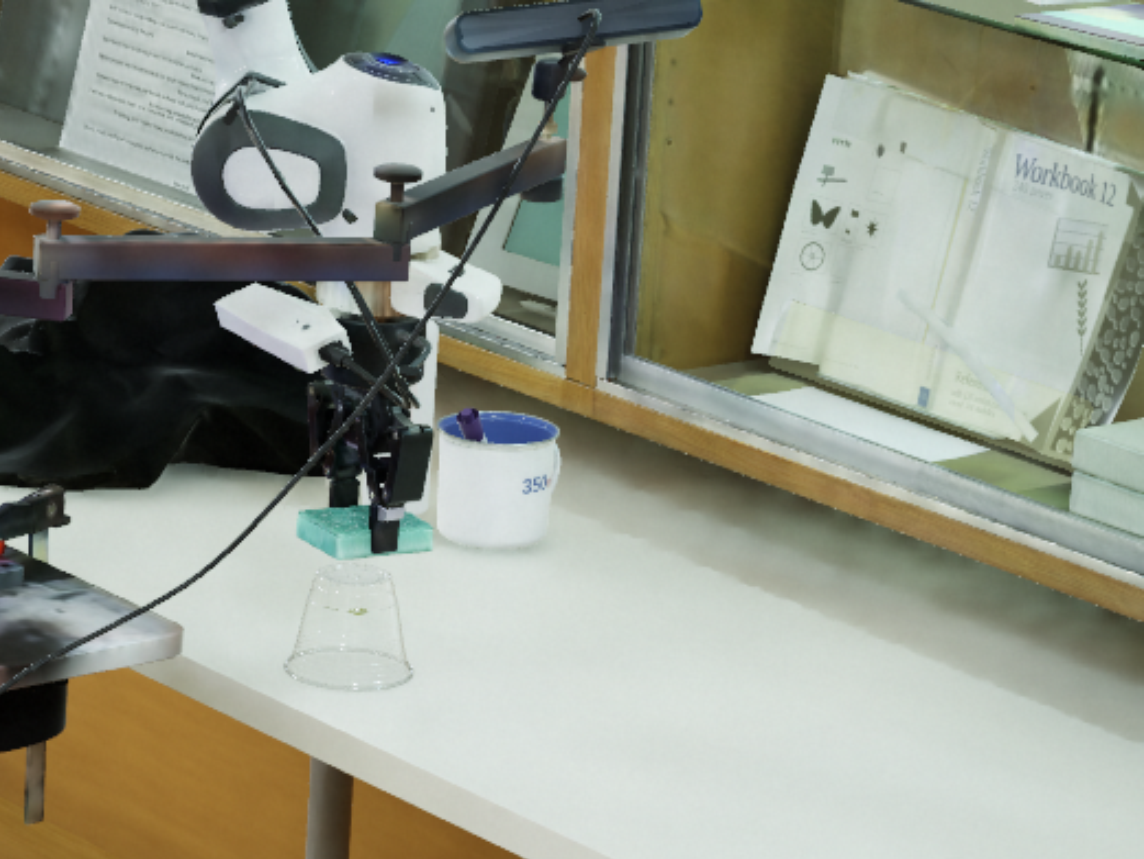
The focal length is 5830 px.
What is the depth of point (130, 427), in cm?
469.5
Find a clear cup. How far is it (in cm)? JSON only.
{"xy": [363, 603], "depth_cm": 421.2}
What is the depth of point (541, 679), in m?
4.26
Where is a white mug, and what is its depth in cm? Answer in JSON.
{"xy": [499, 512], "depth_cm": 455.2}
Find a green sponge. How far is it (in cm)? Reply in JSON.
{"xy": [326, 523], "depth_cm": 420.9}
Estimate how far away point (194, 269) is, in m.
3.73
